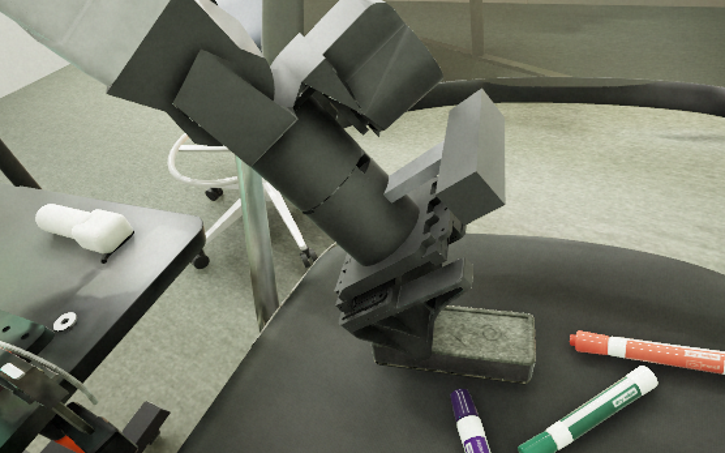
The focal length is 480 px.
distance camera to the green marker at (574, 422) (metres) = 0.337
farthest of the white handheld gadget at (99, 235) and the red marker at (638, 351) = white handheld gadget
true distance the black whiteboard eraser at (483, 332) to the white handheld gadget at (99, 235) (metres) = 0.341
3D distance between the green marker at (574, 422) and the red marker at (638, 351) (metres) = 0.082
the black whiteboard eraser at (483, 332) z-depth (metres) = 0.373
distance from camera to the spot at pixel (89, 52) (metres) = 0.201
estimated depth of the spot at pixel (395, 200) (metres) = 0.295
further back: the spot at pixel (142, 43) or the spot at pixel (424, 272) = spot at pixel (424, 272)
